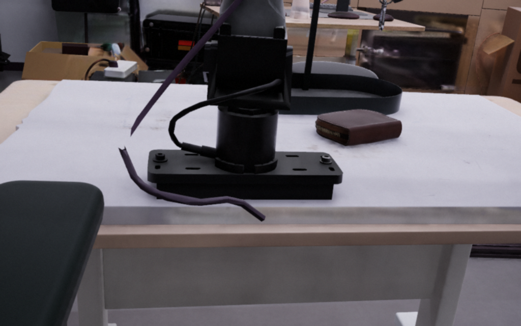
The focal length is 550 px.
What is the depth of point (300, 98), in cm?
85.7
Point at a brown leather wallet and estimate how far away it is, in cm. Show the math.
Pixel: (346, 126)
Edge pixels: (316, 132), (401, 121)
Size in the image = sqrt((401 - 316)^2 + (132 - 121)^2) = 86 px
True size: about 12.0 cm
Distance from the camera = focal length * true size / size in the image = 550 * 12.0 / 86 = 76.7 cm
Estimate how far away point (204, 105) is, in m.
0.522
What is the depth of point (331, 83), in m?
1.020
